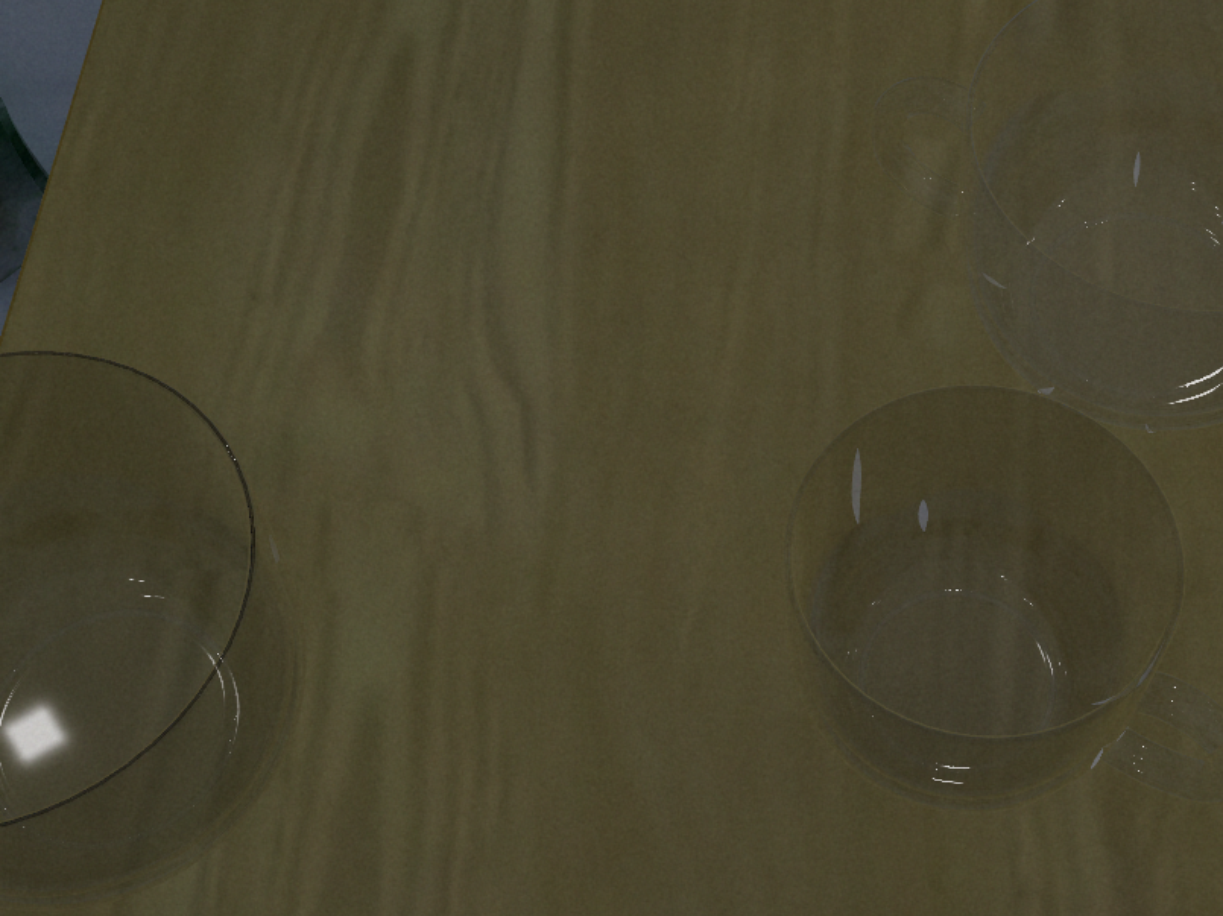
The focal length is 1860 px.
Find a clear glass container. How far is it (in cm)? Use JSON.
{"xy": [1008, 511], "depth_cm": 41.9}
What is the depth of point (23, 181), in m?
1.359
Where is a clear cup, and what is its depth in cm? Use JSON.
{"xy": [1105, 135], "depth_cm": 47.7}
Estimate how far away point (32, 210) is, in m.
1.385
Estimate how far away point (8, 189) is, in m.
1.351
